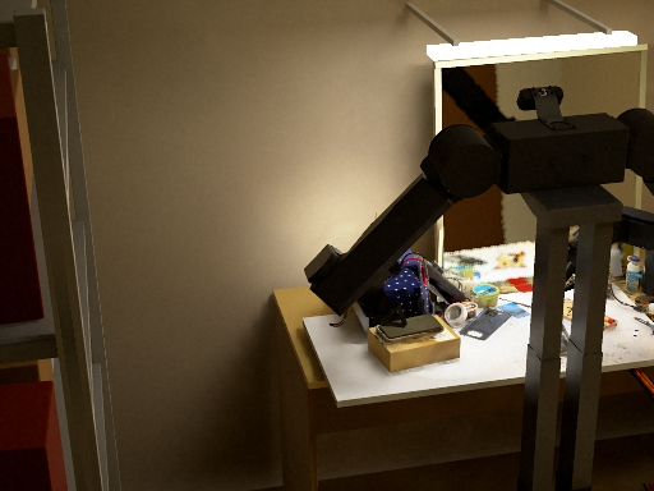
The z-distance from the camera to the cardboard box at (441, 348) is 279 cm.
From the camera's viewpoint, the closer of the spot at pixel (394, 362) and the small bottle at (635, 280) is the spot at pixel (394, 362).
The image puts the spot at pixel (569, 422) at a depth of 251 cm.
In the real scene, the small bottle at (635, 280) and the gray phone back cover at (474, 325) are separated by 53 cm, point to point.
